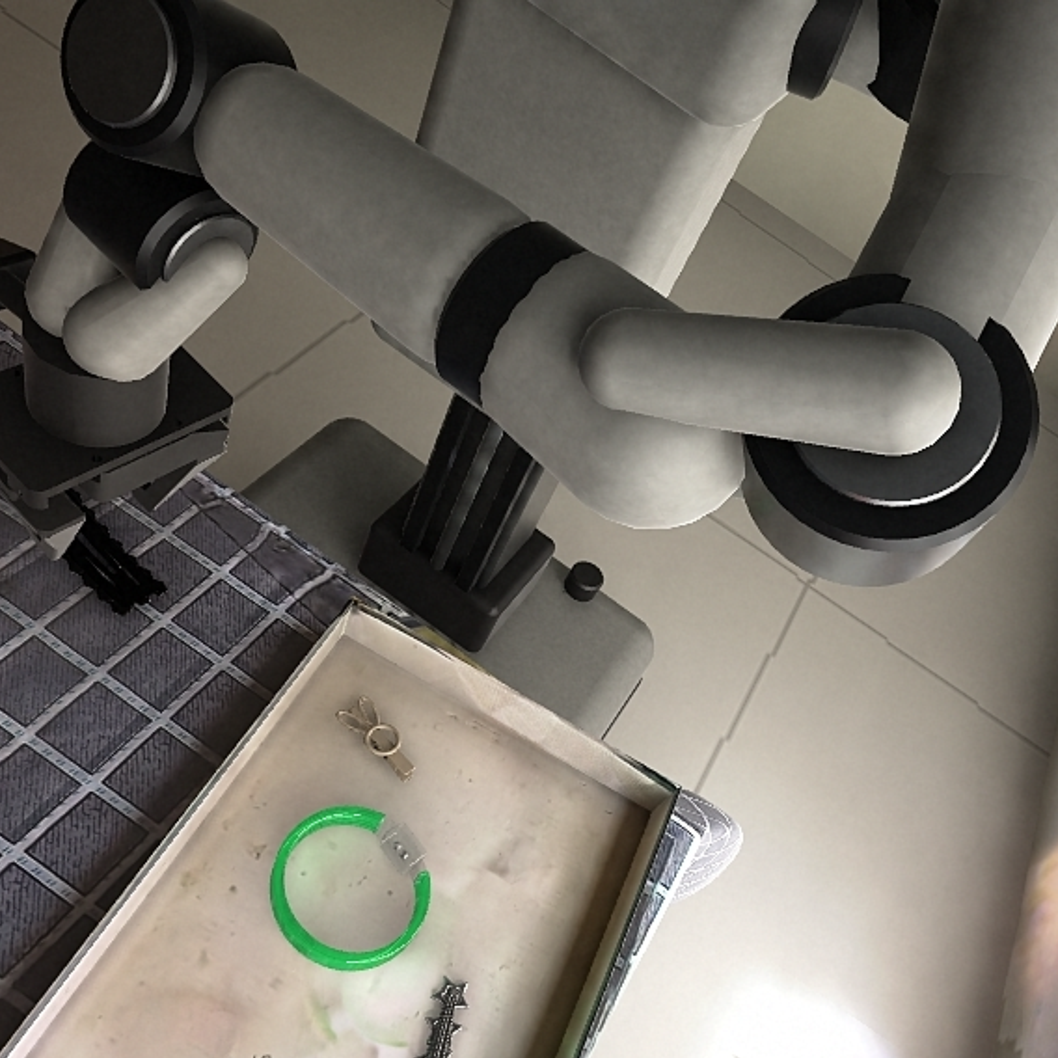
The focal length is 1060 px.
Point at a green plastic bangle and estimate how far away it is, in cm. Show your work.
Position in the image: (395, 850)
Endpoints: (350, 807), (350, 970)
Span in pixels = 970 - 807 = 163 px
Actual span ≈ 7.7 cm
Depth = focal length · actual span / span in pixels = 1060 · 7.7 / 163 = 50.1 cm
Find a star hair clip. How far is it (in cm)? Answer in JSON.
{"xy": [447, 1030], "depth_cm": 49.8}
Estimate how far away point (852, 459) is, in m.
0.31
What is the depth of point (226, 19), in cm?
37.2
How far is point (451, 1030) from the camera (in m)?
0.50
